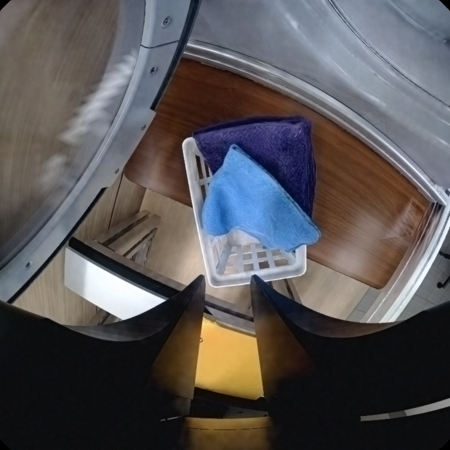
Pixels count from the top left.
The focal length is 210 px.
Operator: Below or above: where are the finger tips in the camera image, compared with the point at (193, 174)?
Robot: below
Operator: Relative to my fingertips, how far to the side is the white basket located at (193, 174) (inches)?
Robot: left 1.2 inches
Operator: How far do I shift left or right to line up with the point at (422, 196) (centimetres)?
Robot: right 30.9 centimetres
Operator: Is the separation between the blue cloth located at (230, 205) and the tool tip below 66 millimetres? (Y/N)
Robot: N
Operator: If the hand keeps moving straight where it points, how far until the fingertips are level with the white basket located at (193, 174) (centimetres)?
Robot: about 10.2 centimetres
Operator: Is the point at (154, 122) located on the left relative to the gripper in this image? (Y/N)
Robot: Y
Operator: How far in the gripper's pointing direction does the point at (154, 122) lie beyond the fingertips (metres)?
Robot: about 0.180 metres
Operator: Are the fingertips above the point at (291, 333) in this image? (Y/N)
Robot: Y
